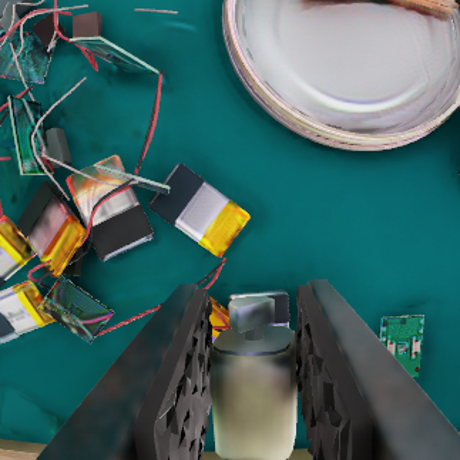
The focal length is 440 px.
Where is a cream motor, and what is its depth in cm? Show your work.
Pixel: (267, 376)
Edge pixels: (210, 382), (295, 380)
Apparent size = √((295 − 210)² + (382 − 380)²) = 85 px
Actual size ≈ 1.6 cm
Depth = focal length × actual size / apparent size = 440 × 1.6 / 85 = 8.3 cm
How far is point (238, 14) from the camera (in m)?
0.134
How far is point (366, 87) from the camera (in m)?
0.137
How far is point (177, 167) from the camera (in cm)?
14.5
